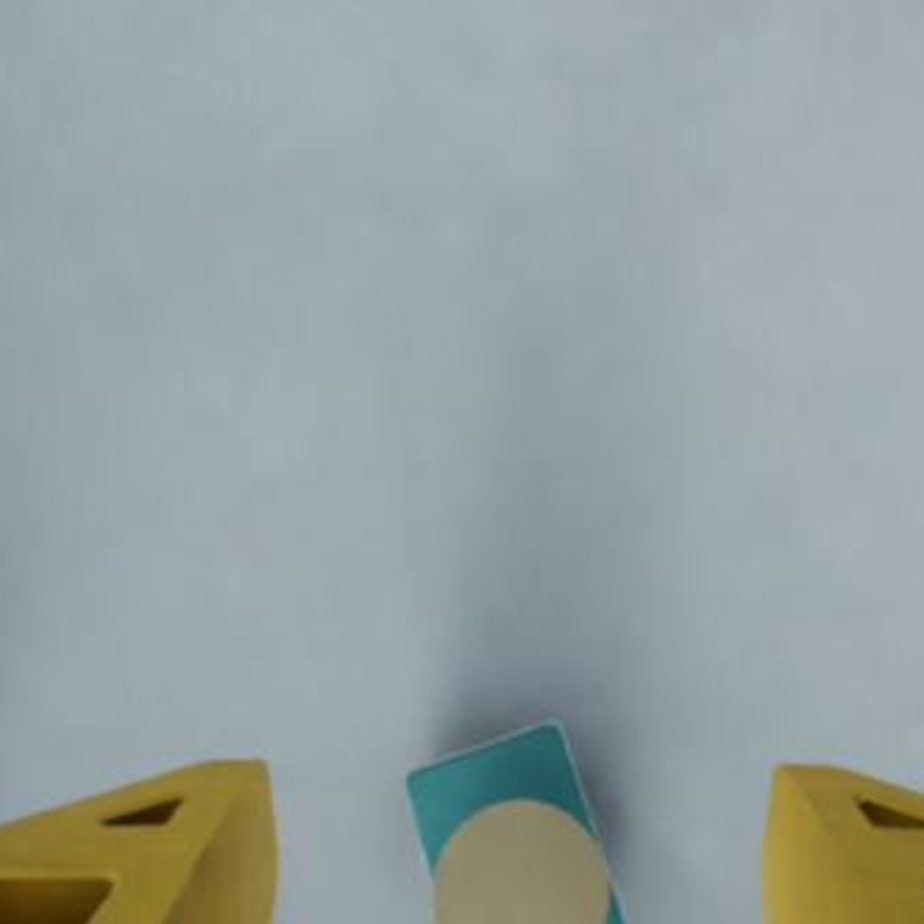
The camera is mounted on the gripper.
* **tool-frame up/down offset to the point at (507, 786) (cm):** 2.7 down
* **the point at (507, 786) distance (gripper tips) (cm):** 4.0
